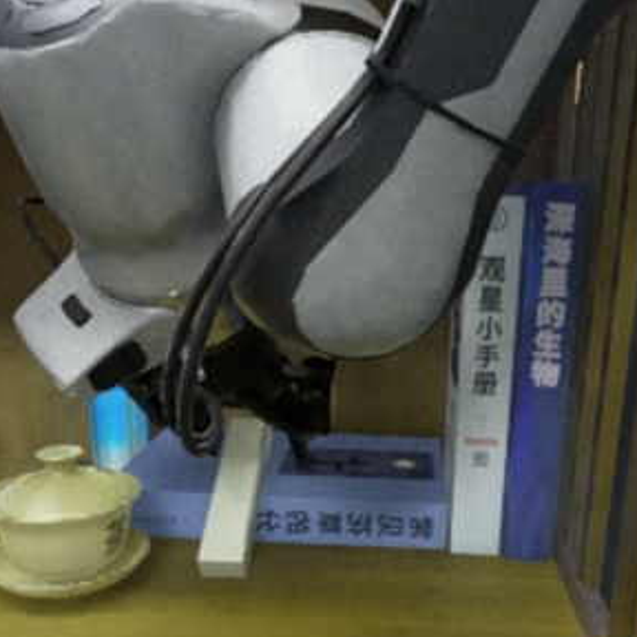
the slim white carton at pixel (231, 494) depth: 0.56 meters
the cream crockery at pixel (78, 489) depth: 0.49 meters
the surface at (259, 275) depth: 0.31 meters
